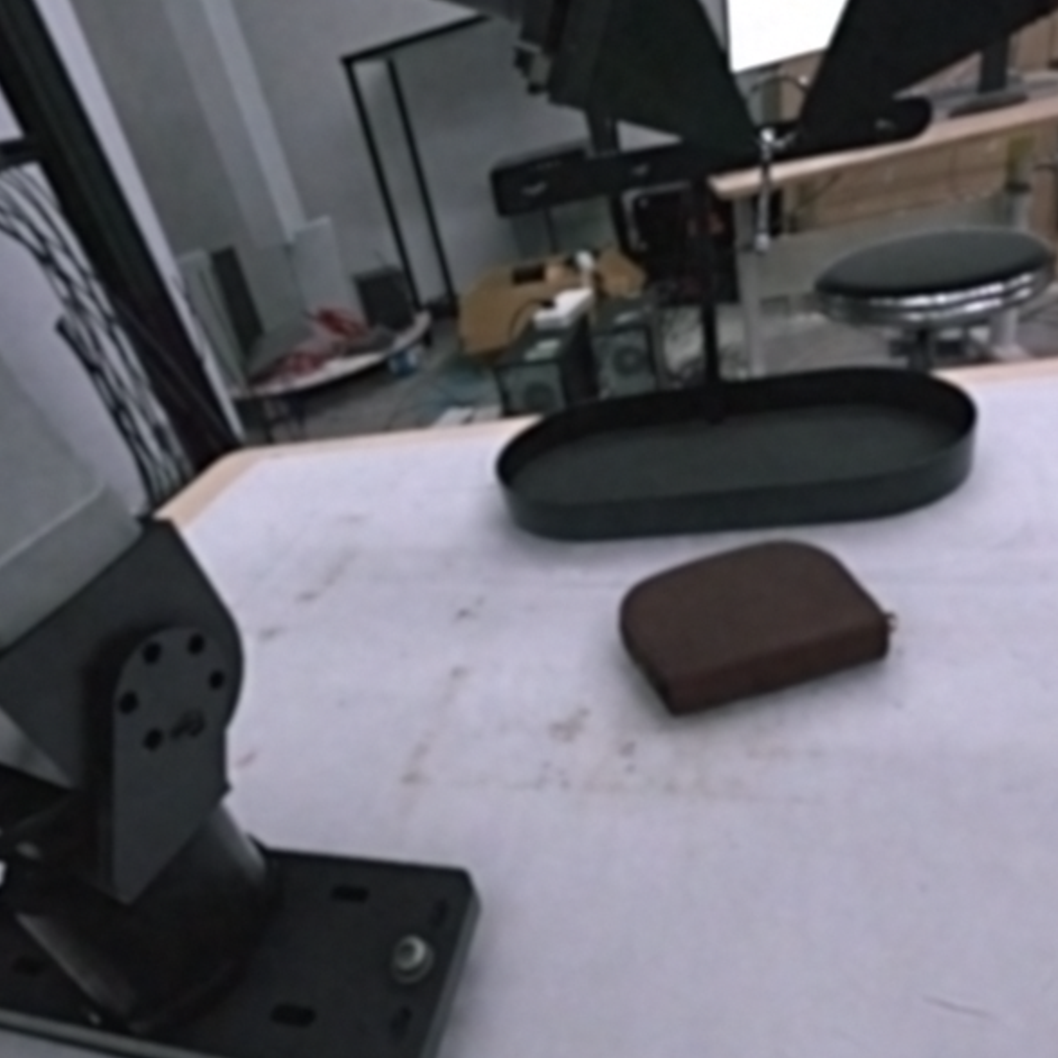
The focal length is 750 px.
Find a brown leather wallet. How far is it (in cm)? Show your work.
Location: (754, 595)
Edges: (627, 657), (864, 589)
Size in the image = sqrt((864 - 627)**2 + (657 - 589)**2) = 247 px
True size ~ 10.9 cm
Distance from the camera = focal length * true size / size in the image = 750 * 10.9 / 247 = 33.1 cm
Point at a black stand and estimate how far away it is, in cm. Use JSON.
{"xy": [851, 455], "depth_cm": 47.6}
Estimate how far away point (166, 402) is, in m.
1.464
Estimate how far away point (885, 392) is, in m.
0.514
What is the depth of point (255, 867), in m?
0.257
